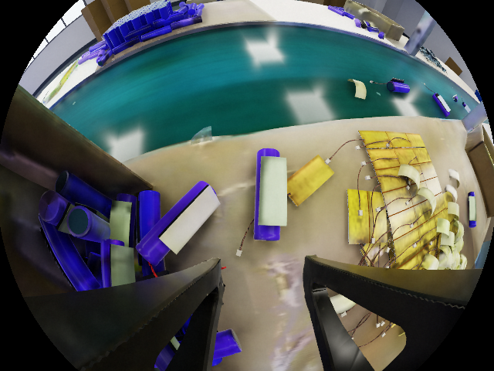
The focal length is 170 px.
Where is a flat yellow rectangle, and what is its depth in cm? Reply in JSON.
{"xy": [310, 180], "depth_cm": 13.7}
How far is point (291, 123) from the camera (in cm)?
16.9
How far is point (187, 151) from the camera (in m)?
0.15
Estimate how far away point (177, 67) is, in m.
0.20
